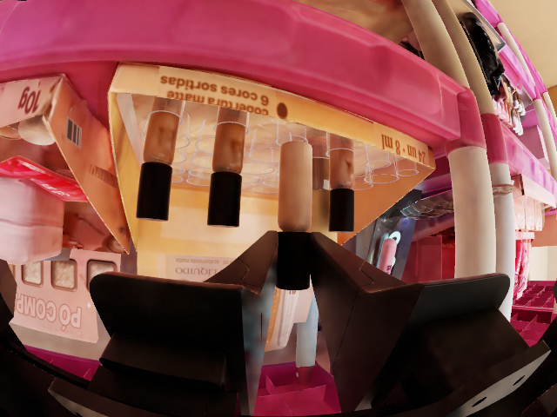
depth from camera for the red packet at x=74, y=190 14.0 cm
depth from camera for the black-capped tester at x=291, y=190 10.3 cm
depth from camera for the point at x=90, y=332 18.2 cm
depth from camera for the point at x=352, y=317 6.1 cm
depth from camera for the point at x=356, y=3 19.8 cm
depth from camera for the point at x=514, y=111 42.9 cm
